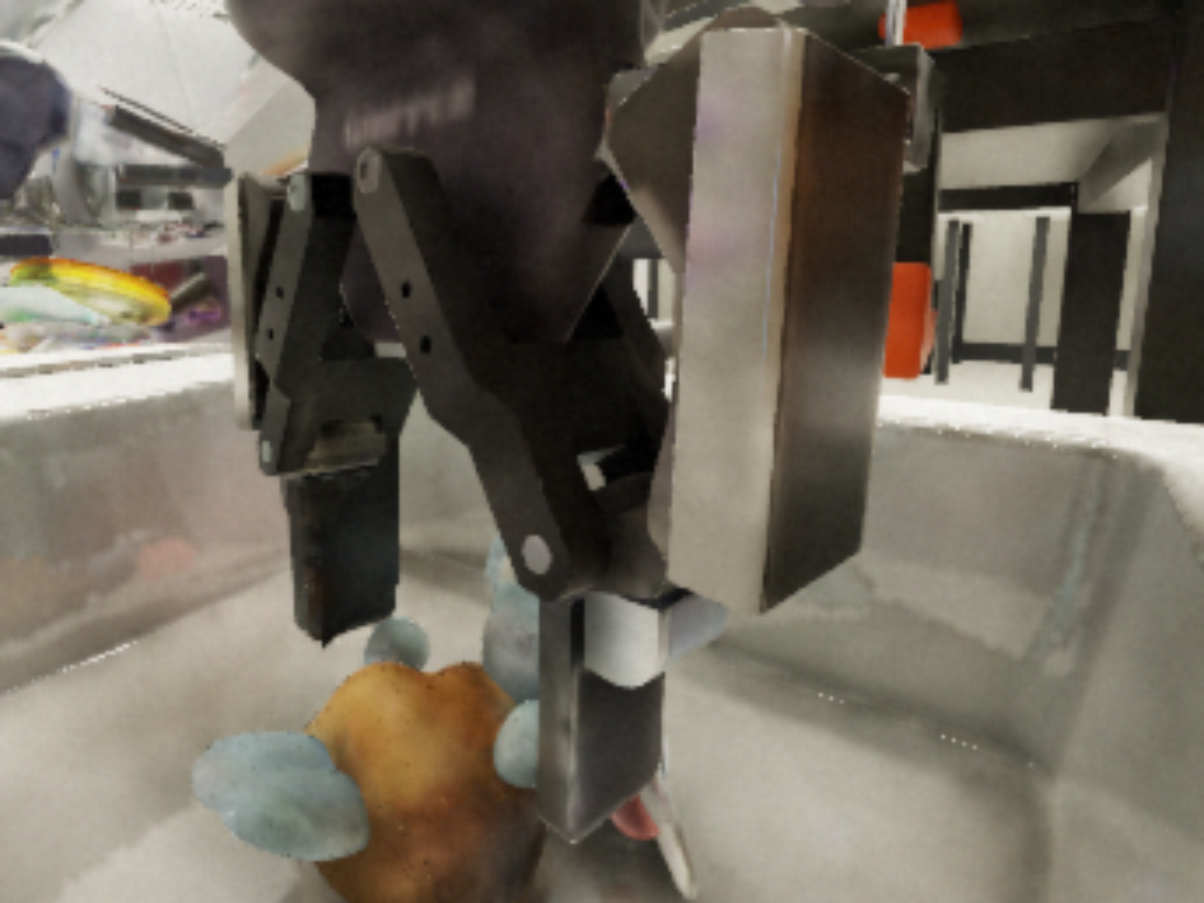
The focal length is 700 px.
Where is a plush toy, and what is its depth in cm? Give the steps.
Position in the image: (446, 820)
Edge pixels: (353, 674), (521, 902)
Span in pixels = sqrt((521 - 353)^2 + (902 - 674)^2) = 283 px
Real span ≈ 4.6 cm
Depth = focal length * real span / span in pixels = 700 * 4.6 / 283 = 11.4 cm
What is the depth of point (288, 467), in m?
0.14
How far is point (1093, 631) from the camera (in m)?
0.13
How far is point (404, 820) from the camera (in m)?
0.11
